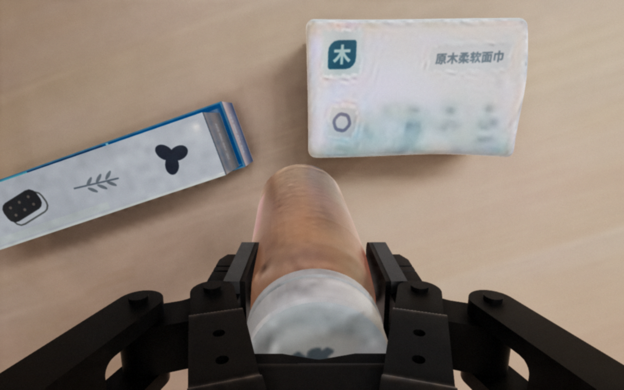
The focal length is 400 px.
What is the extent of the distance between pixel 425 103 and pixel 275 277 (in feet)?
0.628

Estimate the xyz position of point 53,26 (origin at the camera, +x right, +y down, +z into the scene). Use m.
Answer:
(-0.217, -0.142, 0.336)

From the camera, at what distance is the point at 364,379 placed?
0.255 feet

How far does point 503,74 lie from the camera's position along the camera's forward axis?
0.870ft

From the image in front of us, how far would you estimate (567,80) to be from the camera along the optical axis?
1.116 ft

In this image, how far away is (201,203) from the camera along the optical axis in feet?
1.197

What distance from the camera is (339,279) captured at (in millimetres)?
113

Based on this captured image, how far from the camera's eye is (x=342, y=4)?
0.330m

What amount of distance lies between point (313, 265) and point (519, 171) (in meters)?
0.300

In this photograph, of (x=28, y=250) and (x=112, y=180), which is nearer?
(x=112, y=180)

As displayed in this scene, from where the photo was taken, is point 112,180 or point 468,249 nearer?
point 112,180

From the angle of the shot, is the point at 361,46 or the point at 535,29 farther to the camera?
the point at 535,29

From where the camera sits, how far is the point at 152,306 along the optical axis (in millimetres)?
102

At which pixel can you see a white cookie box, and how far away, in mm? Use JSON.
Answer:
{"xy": [87, 181], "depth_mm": 270}

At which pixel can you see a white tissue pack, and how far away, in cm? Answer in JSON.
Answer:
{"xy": [400, 72], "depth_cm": 26.6}

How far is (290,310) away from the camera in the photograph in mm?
101

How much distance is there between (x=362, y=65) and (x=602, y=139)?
23.9 cm

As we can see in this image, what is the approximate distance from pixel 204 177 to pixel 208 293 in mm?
170

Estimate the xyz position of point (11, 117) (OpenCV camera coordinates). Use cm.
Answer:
(-26.4, -6.8, 35.2)
